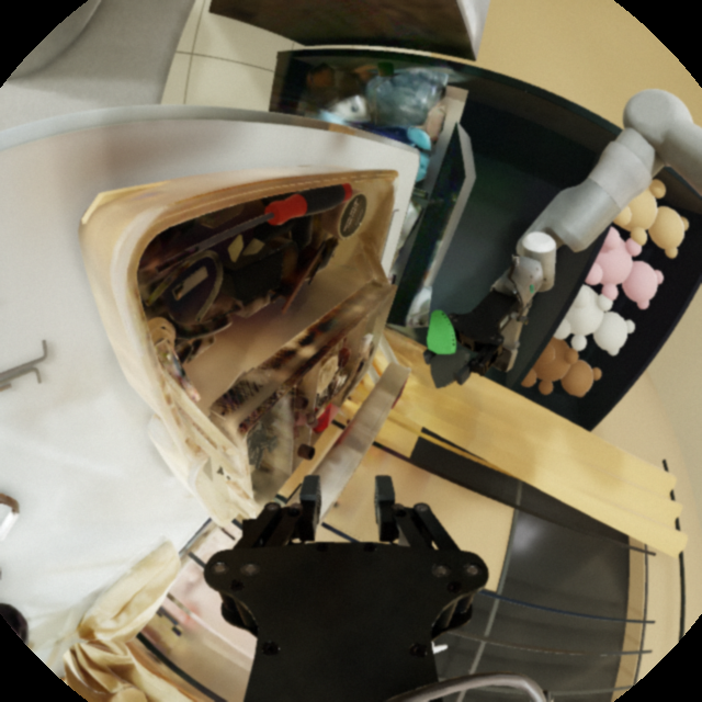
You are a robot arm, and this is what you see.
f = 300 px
Q1. I'd like to know the distance between the spot at (442,357) and the spot at (425,596). Answer in millimetres. Format: JSON
A1. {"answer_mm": 318}

Q2. How far is the spot at (89,247) from me, looking through this camera? Answer in millimetres. Format: JSON
A2. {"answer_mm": 115}

Q3. What's the range from the camera to the spot at (442,357)? Answer in millimetres. Format: JSON
A3. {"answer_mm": 363}

